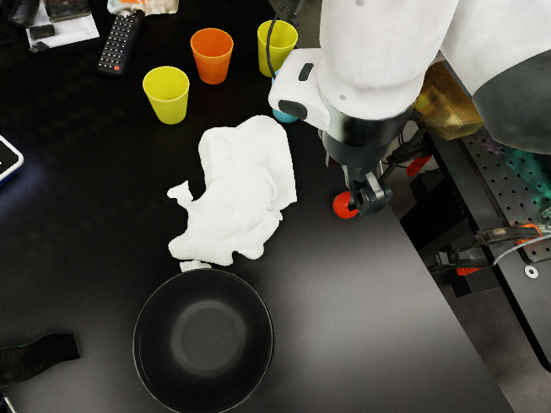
Q1. which of the white paper sheet @ (81, 31) and the white cloth @ (244, 169) does the camera see from farther away
A1. The white paper sheet

Q2. which of the spot at (453, 118) and the spot at (29, 148) does the camera see from farther away
A2. The spot at (29, 148)

Q3. which of the spot at (513, 8) and the spot at (6, 75) does the camera see from farther away
A3. The spot at (6, 75)

Q4. which of the spot at (178, 145) and the spot at (323, 375) does the camera see from farther away
A4. The spot at (178, 145)

Q5. Checking: how far is the yellow cup @ (161, 80) from my camera right now?
A5. About 67.3 centimetres

